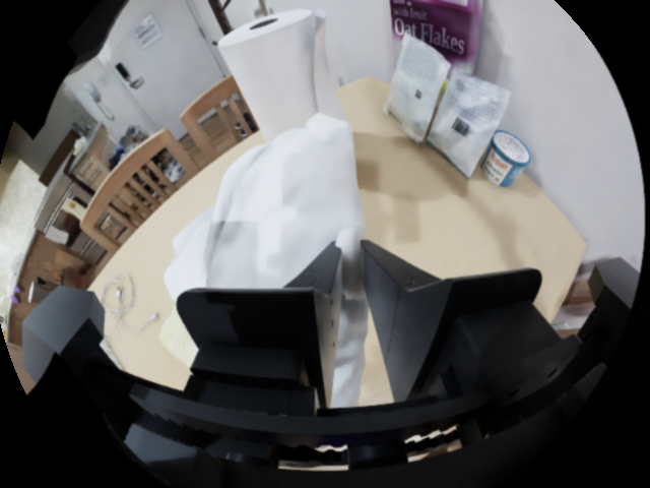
**Question:** Distance of the wooden chair at (205,102) from the lens (cm)? Reply in plain English.
**Answer:** The camera depth at the wooden chair at (205,102) is 55.2 cm.

**Question:** Can you measure the white plastic bag at (456,119) to the wooden chair at (205,102) (cm)? Reply in plain English.
**Answer:** In the real scene, the white plastic bag at (456,119) and the wooden chair at (205,102) are separated by 68.1 cm, point to point.

**Question:** Could you estimate how far the white plastic bag at (456,119) is from the camera (cm)? Reply in plain English.
**Answer:** The white plastic bag at (456,119) is at a depth of 32.7 cm.

**Question:** Out of the surface at (388,82) and the surface at (245,22), which one is the farther away? Reply in plain English.
**Answer:** Of the surface at (388,82) and the surface at (245,22), the more remote from the camera is the surface at (245,22).

**Question:** Distance of the surface at (374,384) from the lens (cm)? Reply in plain English.
**Answer:** The surface at (374,384) has a depth from the camera of 27.4 cm.

**Question:** What is the Euclidean distance between the surface at (352,64) and the surface at (388,82) (cm)? Reply in plain English.
**Answer:** The distance of the surface at (352,64) from the surface at (388,82) is about 15.7 cm.

**Question:** If I drew a straight line from the surface at (353,205) to the surface at (284,199), how long would it be (cm)? Reply in plain English.
**Answer:** As the crow flies, the surface at (353,205) to the surface at (284,199) is 3.8 cm.

**Question:** Estimate the distance that separates the surface at (433,133) and the surface at (245,22). In cm, please. Reply in plain English.
**Answer:** From the surface at (433,133) to the surface at (245,22) it is 131.0 cm.

